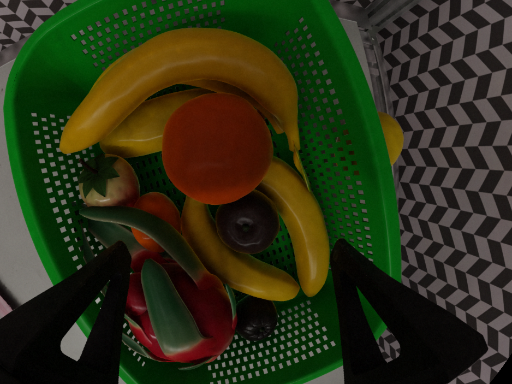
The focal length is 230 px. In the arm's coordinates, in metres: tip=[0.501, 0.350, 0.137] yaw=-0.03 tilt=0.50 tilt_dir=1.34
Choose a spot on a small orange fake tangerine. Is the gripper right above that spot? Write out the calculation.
Small orange fake tangerine: at (164, 208)
Going straight down, the gripper lands at: (221, 214)
Offset right in the image ≈ -0.046 m
Offset up in the image ≈ 0.003 m
Image right, in the arm's axes = (cos(yaw), sin(yaw)) = (cos(-0.03), sin(-0.03)) = (1.000, -0.030)
Image up, in the arm's axes = (-sin(yaw), cos(yaw)) = (0.030, 1.000)
Move = offset right × image right + offset up × image up = -0.046 × (1.000, -0.030) + 0.003 × (0.030, 1.000) = (-0.046, 0.004) m
Goal = tip + move = (0.501, 0.350) + (-0.046, 0.004) = (0.455, 0.354) m
Length of the move = √((-0.046)² + 0.004²) = 0.046 m
Lined up (within 0.02 m)? 0.046 ≥ 0.02, so no
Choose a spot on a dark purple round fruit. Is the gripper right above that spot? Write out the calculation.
Dark purple round fruit: at (256, 220)
Going straight down, the gripper lands at: (221, 214)
Offset right in the image ≈ 0.025 m
Offset up in the image ≈ -0.003 m
Image right, in the arm's axes = (cos(yaw), sin(yaw)) = (cos(-0.03), sin(-0.03)) = (1.000, -0.030)
Image up, in the arm's axes = (-sin(yaw), cos(yaw)) = (0.030, 1.000)
Move = offset right × image right + offset up × image up = 0.025 × (1.000, -0.030) + (-0.003) × (0.030, 1.000) = (0.025, -0.004) m
Goal = tip + move = (0.501, 0.350) + (0.025, -0.004) = (0.526, 0.346) m
Length of the move = √(0.025² + (-0.004)²) = 0.025 m
Lined up (within 0.02 m)? 0.025 ≥ 0.02, so no
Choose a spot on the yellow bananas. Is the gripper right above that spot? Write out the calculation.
Yellow bananas: at (209, 61)
Going straight down, the gripper lands at: (221, 214)
Offset right in the image ≈ -0.010 m
Offset up in the image ≈ 0.098 m
Image right, in the arm's axes = (cos(yaw), sin(yaw)) = (cos(-0.03), sin(-0.03)) = (1.000, -0.030)
Image up, in the arm's axes = (-sin(yaw), cos(yaw)) = (0.030, 1.000)
Move = offset right × image right + offset up × image up = -0.010 × (1.000, -0.030) + 0.098 × (0.030, 1.000) = (-0.007, 0.098) m
Goal = tip + move = (0.501, 0.350) + (-0.007, 0.098) = (0.494, 0.448) m
Length of the move = √((-0.007)² + 0.098²) = 0.098 m
Lined up (within 0.02 m)? 0.098 ≥ 0.02, so no
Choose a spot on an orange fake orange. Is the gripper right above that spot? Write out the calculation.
Orange fake orange: at (212, 127)
Going straight down, the gripper lands at: (221, 214)
Offset right in the image ≈ -0.008 m
Offset up in the image ≈ 0.058 m
Image right, in the arm's axes = (cos(yaw), sin(yaw)) = (cos(-0.03), sin(-0.03)) = (1.000, -0.030)
Image up, in the arm's axes = (-sin(yaw), cos(yaw)) = (0.030, 1.000)
Move = offset right × image right + offset up × image up = -0.008 × (1.000, -0.030) + 0.058 × (0.030, 1.000) = (-0.006, 0.058) m
Goal = tip + move = (0.501, 0.350) + (-0.006, 0.058) = (0.495, 0.408) m
Length of the move = √((-0.006)² + 0.058²) = 0.058 m
Lined up (within 0.02 m)? 0.058 ≥ 0.02, so no
